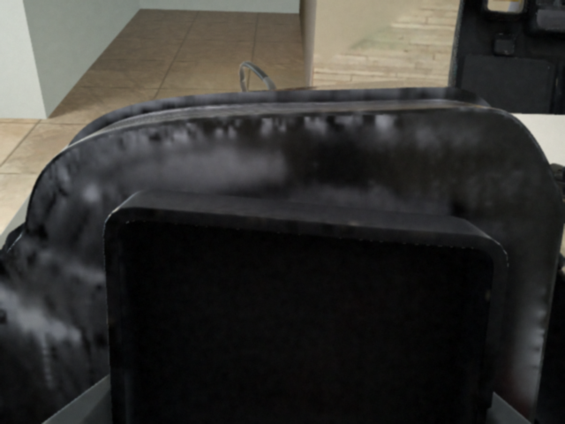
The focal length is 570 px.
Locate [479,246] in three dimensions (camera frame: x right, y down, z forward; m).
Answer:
(0.029, 0.005, 0.084)

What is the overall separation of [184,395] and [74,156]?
48 mm

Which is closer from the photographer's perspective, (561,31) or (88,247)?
(88,247)

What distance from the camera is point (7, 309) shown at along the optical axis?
0.11 meters

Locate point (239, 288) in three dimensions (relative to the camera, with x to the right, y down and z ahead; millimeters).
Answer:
(-8, 14, 101)

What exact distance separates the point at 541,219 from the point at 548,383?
0.04 metres

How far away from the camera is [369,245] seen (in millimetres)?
97

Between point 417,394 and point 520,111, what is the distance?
3.096ft

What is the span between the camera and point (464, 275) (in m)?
0.10

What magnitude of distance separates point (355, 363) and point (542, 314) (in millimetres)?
34

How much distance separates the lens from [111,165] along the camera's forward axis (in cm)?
10.3

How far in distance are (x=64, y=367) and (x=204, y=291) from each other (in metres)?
0.04

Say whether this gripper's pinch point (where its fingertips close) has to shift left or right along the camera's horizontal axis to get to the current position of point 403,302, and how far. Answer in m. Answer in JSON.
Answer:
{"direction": "right", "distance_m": 0.019}

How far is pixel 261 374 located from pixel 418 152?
0.05 meters

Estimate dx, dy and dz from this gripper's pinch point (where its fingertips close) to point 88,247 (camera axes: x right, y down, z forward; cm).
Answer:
(-3.9, -2.9, 0.0)

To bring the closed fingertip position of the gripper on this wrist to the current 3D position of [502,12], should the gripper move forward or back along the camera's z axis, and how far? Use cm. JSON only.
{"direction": "forward", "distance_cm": 80.0}

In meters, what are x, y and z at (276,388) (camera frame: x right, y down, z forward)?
(-0.001, 0.033, 0.105)

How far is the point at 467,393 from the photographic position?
0.10 metres

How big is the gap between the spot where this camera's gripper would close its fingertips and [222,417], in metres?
0.01

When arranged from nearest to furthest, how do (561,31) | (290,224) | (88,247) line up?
(290,224) → (88,247) → (561,31)

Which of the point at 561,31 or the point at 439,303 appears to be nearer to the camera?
the point at 439,303

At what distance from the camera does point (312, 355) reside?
103 mm

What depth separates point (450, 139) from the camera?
0.10 metres

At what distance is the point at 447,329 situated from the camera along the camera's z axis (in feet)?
0.33

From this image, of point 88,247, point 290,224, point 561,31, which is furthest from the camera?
point 561,31

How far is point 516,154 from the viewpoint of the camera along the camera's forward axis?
0.10 meters

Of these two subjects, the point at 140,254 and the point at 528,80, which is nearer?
the point at 140,254
